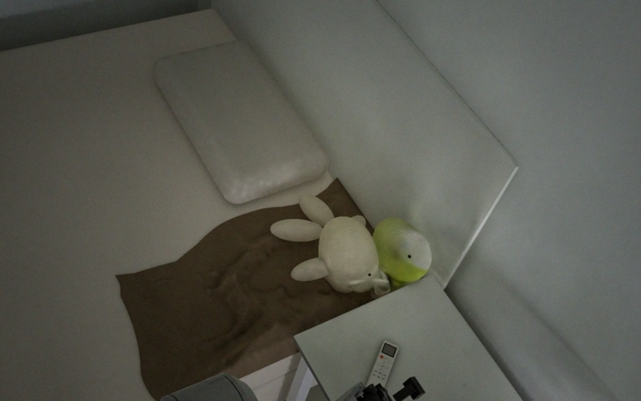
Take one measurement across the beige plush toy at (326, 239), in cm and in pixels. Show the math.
True size ~ 19.6 cm
Edges: (310, 280), (336, 217)
Size in pixels = sqrt((336 - 310)**2 + (280 - 217)**2) = 68 px
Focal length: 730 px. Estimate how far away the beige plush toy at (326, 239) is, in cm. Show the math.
Distance from the camera = focal length * true size / size in pixels = 730 * 19.6 / 68 = 210.4 cm
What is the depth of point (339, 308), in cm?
208.3
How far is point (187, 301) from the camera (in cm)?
208.5
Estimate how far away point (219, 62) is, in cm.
255.0
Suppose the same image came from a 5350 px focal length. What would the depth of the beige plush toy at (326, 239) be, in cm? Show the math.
Distance from the camera = focal length * true size / size in pixels = 5350 * 19.6 / 68 = 1542.1 cm
